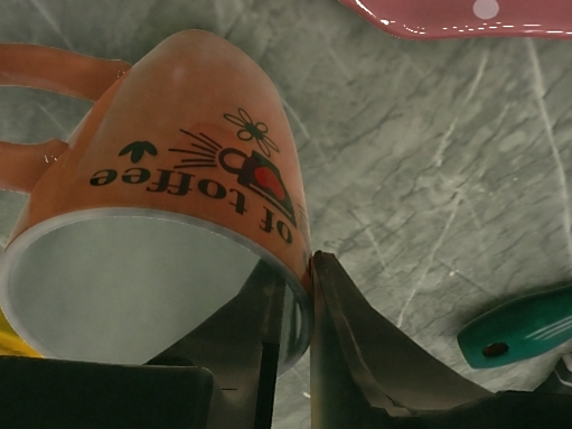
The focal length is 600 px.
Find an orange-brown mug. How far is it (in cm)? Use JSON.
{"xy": [162, 235], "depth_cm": 18.6}
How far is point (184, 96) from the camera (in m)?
0.14
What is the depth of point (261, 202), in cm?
12.0
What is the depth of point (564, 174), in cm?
22.8
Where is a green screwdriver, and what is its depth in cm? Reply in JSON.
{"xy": [571, 314], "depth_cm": 26.3}
